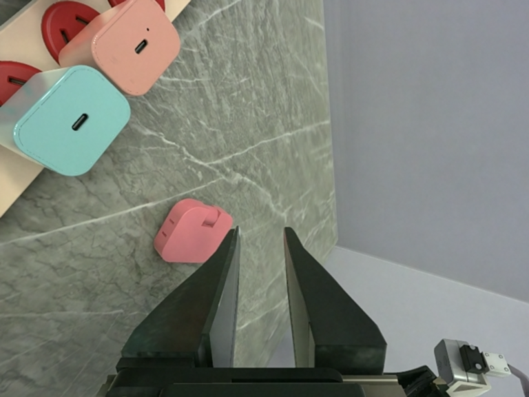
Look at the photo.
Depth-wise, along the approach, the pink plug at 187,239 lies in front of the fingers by 69 mm.
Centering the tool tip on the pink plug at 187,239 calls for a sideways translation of 68 mm left.
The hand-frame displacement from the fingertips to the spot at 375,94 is 195 mm right, 103 mm up and 358 mm forward.
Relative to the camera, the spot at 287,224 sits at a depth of 427 mm.
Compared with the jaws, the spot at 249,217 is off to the left.
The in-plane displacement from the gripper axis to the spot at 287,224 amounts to 38 mm right and 102 mm down.
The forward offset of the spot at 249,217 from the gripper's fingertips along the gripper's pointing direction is 176 mm.
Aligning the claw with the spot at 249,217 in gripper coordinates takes 19 mm left and 55 mm down.
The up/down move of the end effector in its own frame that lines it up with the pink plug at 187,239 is 29 mm down.
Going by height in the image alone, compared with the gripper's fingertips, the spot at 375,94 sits higher.
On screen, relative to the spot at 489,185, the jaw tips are lower.
